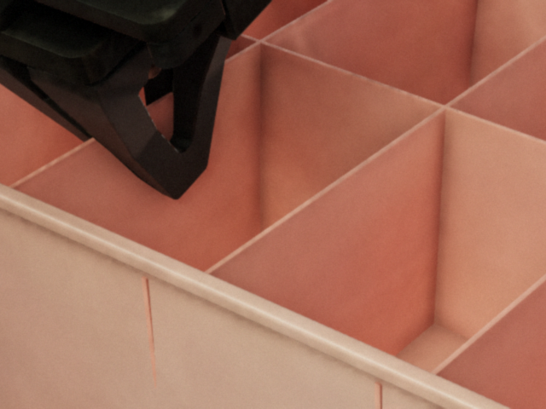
Of point (224,186) and point (95,396), the one sitting further away is point (224,186).
The camera depth at point (78,248) is forty-one centimetres.
In camera coordinates, point (508,334) has a depth of forty centimetres.
Of the two, point (376,354) and point (539,144), the farther is point (539,144).
Point (50,350) lies at roughly forty-three centimetres from the camera.
Point (376,354) lies at a distance from point (224,186) of about sixteen centimetres.
